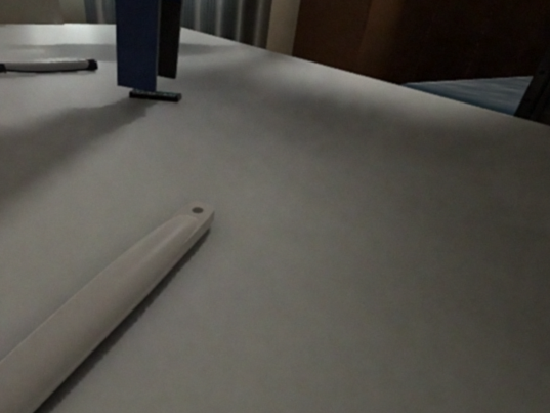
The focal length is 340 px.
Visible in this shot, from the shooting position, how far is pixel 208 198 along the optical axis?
130 mm

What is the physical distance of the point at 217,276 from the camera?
3.72 inches

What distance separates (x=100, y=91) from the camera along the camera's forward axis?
0.243 m

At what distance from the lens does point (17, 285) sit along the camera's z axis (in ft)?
0.251

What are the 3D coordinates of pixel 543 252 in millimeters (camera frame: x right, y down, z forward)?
(82, 14, 134)

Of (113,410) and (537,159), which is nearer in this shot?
(113,410)

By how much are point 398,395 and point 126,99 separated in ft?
0.775

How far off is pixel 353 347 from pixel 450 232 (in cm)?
7.1

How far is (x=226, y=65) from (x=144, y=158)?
0.281 metres

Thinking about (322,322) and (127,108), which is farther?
(127,108)

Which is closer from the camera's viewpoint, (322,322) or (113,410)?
(113,410)

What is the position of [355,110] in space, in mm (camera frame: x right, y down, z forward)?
(52, -72, 270)

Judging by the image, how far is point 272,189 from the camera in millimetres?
144

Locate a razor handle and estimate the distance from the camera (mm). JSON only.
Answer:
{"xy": [53, 67], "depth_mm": 276}

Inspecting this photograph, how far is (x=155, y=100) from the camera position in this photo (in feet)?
0.776

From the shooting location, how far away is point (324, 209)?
0.446 feet

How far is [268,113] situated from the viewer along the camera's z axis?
0.786 ft

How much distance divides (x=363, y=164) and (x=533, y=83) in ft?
1.817
